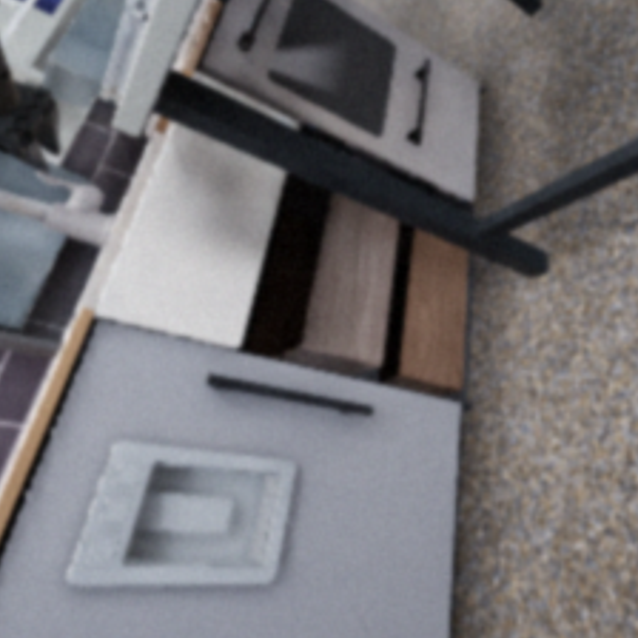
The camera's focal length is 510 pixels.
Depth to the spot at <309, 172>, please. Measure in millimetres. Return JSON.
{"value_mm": 574}
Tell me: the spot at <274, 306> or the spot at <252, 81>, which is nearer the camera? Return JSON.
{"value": "spot at <252, 81>"}
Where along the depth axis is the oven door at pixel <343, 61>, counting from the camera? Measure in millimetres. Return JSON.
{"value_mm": 814}
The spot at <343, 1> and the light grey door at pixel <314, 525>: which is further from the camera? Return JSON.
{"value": "spot at <343, 1>"}
